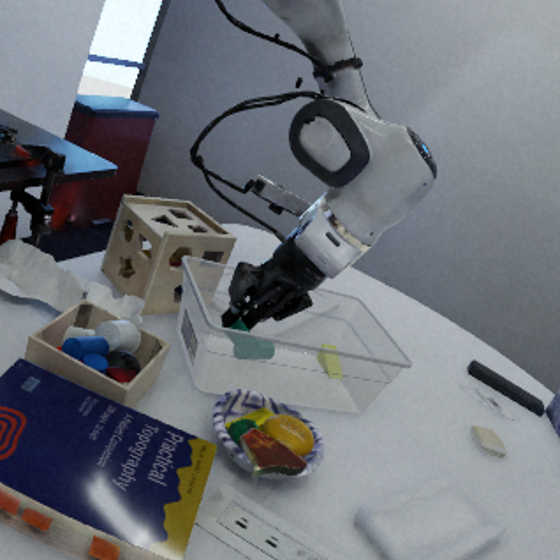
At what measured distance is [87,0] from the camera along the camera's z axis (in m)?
2.013

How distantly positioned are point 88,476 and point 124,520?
5.7cm

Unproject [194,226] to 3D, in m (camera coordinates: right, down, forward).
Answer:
(-0.138, -0.088, 0.941)

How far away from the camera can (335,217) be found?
2.272ft

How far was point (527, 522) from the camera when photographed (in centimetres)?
80.8

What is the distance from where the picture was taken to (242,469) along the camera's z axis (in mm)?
663

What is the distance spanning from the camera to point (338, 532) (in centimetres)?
63.1

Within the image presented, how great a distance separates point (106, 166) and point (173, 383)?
444mm

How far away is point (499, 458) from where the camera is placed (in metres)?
0.951

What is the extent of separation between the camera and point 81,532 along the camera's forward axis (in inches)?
17.46

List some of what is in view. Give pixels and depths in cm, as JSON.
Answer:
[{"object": "thick blue book", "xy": [94, 464], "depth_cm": 50.9}, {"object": "white rectangular slab", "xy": [423, 523], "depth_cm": 67.7}]

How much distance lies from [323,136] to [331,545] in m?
0.463

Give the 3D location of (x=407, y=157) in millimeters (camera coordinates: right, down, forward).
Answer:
(147, -138, 648)

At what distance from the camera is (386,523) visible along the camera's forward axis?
2.105 ft
